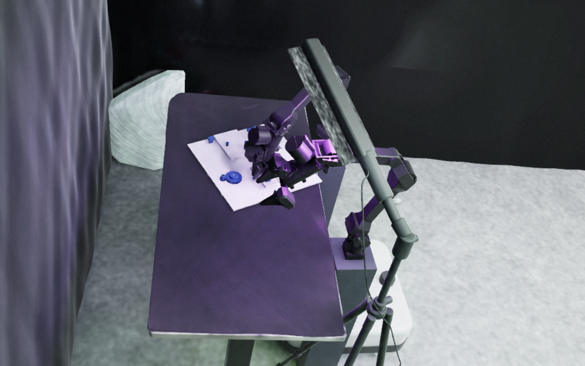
Comparing how far the spot at (188, 239) and the light stand at (319, 66) are from the camera, the nearer is the light stand at (319, 66).
In camera coordinates, the spot at (519, 223) has a depth of 3.39 m.
The light stand at (319, 66) and the spot at (188, 239) sit about 0.74 m from each other.
The photo places the spot at (530, 317) at a depth of 2.91 m.
The distance from the camera to the spot at (136, 292) is 2.64 m.
The z-distance from the camera to the spot at (184, 268) is 1.84 m.
The estimated depth of the spot at (265, 213) from the camera is 2.07 m.
The spot at (534, 335) appears at a camera distance of 2.84 m.
